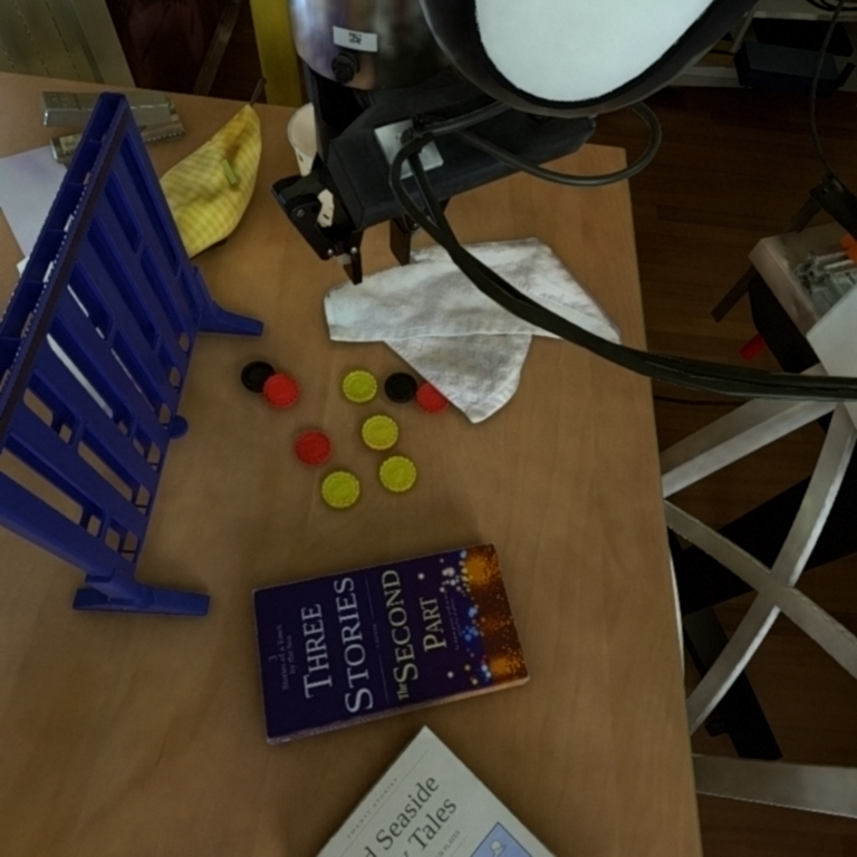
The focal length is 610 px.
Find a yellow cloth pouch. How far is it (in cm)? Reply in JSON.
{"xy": [223, 177], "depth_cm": 61.5}
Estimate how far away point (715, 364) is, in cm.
21.4
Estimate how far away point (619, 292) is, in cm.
65.2
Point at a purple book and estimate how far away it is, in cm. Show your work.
Position in the image: (406, 628)
Edges: (260, 668), (510, 607)
Apparent size = sqrt((510 - 260)^2 + (668 - 607)^2) = 257 px
True size ≈ 19.0 cm
Distance = focal length * true size / apparent size = 610 * 19.0 / 257 = 45.1 cm
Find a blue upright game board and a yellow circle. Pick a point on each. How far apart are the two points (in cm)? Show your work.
Blue upright game board: at (124, 276), depth ≈ 40.5 cm
Yellow circle: at (335, 493), depth ≈ 52.1 cm
Offset in the image plane ≈ 20.0 cm
Depth offset = 52.1 - 40.5 = 11.6 cm
Straight-line distance = sqrt(offset in the image plane^2 + depth offset^2) = sqrt(20.0^2 + 11.6^2) = 23.1 cm
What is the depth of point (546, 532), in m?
0.525
